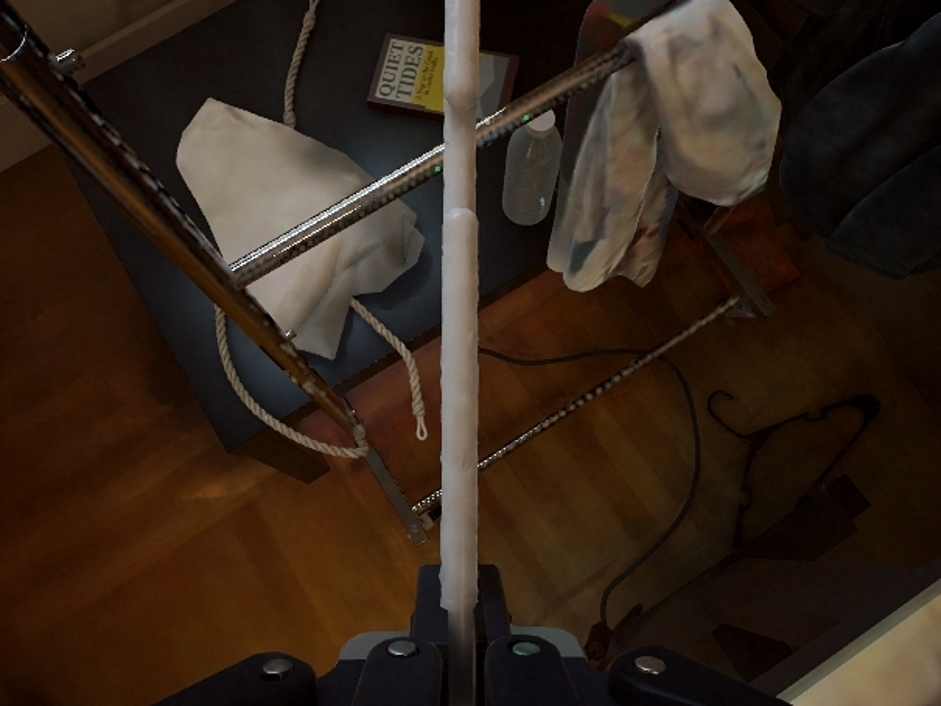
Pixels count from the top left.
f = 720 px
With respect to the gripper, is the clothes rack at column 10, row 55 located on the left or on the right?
Left.

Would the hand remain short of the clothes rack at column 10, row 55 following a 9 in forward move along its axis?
Nope.

